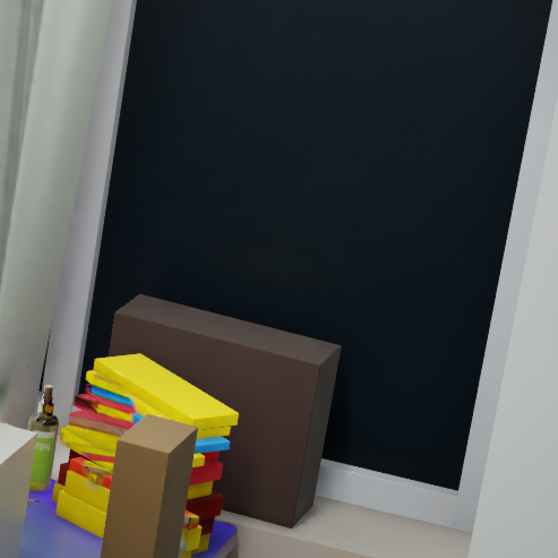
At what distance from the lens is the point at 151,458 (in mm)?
3935

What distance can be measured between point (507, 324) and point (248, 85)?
0.501m

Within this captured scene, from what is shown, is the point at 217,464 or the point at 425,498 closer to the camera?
the point at 217,464

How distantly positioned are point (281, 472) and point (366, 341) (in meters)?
0.242

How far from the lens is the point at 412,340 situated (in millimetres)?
4447

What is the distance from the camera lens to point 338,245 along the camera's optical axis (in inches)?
174.58

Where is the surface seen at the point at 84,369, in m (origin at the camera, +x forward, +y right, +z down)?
(4.580, -0.289, 0.134)

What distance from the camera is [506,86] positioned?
431.4 centimetres

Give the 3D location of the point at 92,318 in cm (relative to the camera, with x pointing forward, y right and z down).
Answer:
(455.5, -27.6, 5.8)

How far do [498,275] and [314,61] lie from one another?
15.80 inches

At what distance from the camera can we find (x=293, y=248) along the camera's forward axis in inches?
175.27

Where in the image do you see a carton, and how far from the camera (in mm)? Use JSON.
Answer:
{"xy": [154, 551], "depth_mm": 3968}

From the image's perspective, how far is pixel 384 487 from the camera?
14.725ft

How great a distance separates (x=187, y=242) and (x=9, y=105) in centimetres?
37.5

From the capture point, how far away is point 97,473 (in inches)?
166.74

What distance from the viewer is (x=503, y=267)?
171.44 inches
